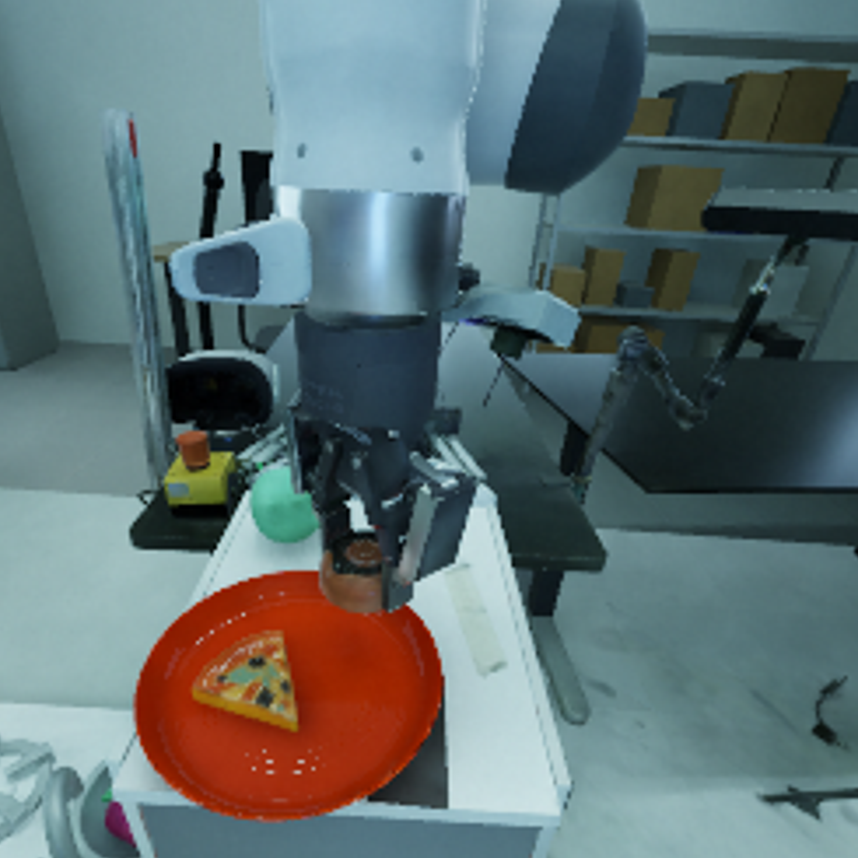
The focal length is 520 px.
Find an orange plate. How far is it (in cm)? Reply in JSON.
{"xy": [215, 751], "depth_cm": 29.2}
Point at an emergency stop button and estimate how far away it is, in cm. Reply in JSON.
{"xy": [215, 474], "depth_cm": 66.5}
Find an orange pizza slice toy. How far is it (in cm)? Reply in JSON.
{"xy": [264, 691], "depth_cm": 30.8}
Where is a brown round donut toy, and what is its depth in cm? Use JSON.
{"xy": [348, 555], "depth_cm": 33.2}
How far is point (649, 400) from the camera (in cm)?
117.9
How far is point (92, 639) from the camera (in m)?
1.40
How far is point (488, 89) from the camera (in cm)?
24.6
